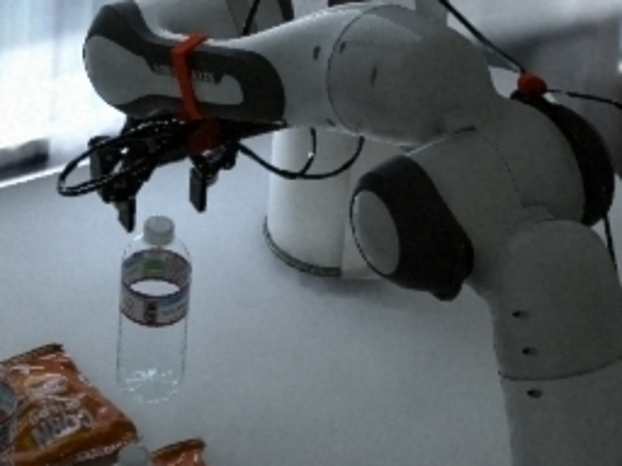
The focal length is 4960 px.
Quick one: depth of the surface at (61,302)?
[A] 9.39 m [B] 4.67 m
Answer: B
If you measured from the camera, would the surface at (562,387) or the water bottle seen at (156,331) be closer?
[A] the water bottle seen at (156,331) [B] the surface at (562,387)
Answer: B
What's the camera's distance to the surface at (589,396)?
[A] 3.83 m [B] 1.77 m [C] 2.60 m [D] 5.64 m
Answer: A
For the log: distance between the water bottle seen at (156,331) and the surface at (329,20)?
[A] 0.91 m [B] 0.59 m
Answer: B
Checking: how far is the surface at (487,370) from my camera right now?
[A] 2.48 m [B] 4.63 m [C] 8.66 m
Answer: B
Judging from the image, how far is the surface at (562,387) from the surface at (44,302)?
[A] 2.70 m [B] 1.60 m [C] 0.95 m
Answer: C
